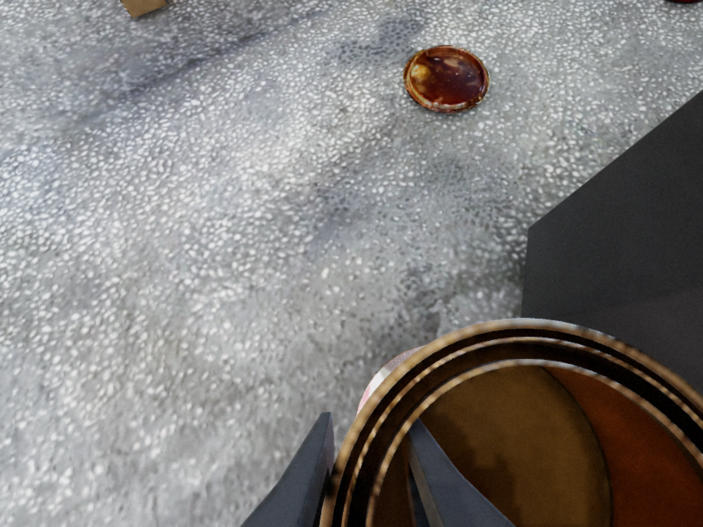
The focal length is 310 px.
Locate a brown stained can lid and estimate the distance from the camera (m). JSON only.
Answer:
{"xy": [424, 82], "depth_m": 0.377}

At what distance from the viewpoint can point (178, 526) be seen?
259 millimetres

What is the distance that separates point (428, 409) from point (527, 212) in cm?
27.5

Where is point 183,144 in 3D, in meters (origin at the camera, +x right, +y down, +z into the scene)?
(-0.195, -0.140, 0.371)

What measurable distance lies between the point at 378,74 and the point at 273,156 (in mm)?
172

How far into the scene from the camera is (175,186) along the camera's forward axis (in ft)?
1.164

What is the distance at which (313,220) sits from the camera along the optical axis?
333 millimetres

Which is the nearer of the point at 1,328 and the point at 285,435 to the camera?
the point at 285,435

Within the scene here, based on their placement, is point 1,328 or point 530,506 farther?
point 1,328

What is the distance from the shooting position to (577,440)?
0.124 metres

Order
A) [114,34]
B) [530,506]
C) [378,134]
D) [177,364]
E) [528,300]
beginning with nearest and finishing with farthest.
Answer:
[530,506], [528,300], [177,364], [378,134], [114,34]

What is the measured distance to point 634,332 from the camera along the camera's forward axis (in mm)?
146

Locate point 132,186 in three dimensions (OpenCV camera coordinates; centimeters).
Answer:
(-24.3, -8.7, 35.8)

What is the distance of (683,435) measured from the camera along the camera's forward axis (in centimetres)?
7.2

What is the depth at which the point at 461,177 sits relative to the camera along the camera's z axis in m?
0.339

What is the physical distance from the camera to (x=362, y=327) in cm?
29.7

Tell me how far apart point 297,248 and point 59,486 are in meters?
0.284

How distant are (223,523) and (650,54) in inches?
27.34
